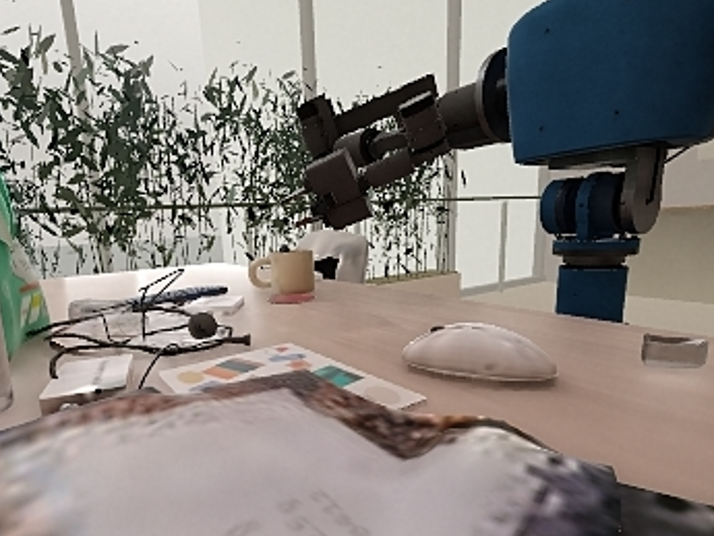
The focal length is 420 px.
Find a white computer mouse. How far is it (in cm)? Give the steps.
Location: (460, 344)
Endpoints: (478, 378), (484, 325)
Apparent size = √((484 − 478)² + (378 − 325)²) = 53 px
Physical size ≈ 4.7 cm
Distance = focal length × physical size ÷ apparent size = 420 × 4.7 ÷ 53 = 37.2 cm
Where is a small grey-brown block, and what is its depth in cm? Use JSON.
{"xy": [686, 352], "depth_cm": 35.8}
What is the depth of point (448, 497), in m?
0.187
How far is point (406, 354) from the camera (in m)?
0.396
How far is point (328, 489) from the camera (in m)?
0.189
